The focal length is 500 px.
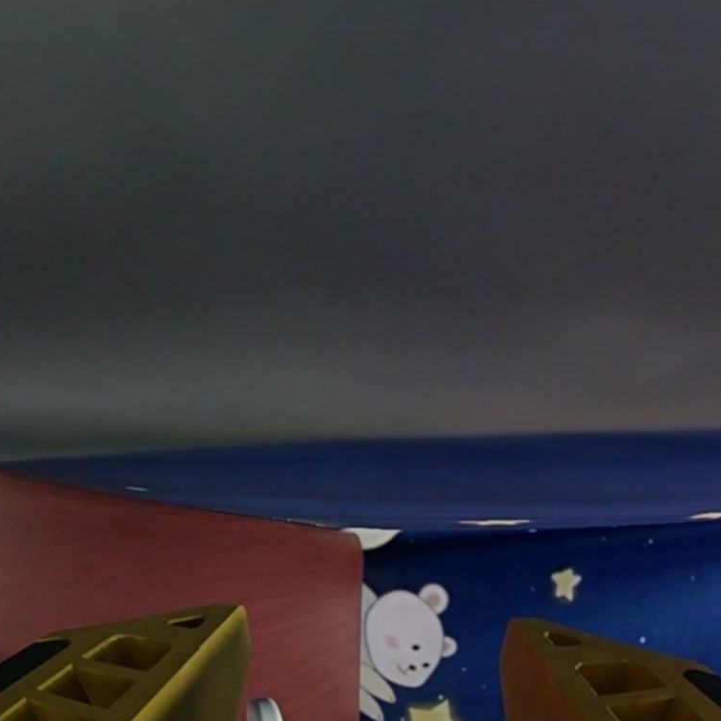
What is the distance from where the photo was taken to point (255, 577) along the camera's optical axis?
40.4 cm

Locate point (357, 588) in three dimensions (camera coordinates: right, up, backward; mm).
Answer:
(-7, -319, -646)

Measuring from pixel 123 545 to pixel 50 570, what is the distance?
2.36 inches

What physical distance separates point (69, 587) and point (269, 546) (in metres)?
0.237

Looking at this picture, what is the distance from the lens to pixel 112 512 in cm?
26.3

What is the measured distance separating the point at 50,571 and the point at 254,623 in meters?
0.230

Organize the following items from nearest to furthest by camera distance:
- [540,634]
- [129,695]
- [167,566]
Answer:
[129,695] → [540,634] → [167,566]

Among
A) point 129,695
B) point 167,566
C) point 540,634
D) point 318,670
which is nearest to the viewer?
point 129,695

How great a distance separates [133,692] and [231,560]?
0.358 metres

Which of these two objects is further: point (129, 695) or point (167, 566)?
point (167, 566)

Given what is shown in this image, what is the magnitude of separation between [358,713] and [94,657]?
707 mm

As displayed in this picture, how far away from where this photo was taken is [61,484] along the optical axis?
230 mm

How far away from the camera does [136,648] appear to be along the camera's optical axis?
64 mm

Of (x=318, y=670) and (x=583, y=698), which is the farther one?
(x=318, y=670)

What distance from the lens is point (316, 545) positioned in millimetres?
536

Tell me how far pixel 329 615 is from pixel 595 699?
56.8cm

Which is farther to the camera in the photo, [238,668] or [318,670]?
[318,670]

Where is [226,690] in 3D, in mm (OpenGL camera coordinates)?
(-25, -57, -71)

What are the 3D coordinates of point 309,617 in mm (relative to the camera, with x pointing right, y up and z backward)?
(-59, -280, -493)

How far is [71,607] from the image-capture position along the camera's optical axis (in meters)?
0.216

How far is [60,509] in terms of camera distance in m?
0.226

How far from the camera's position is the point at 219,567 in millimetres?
358

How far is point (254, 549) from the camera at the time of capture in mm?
411
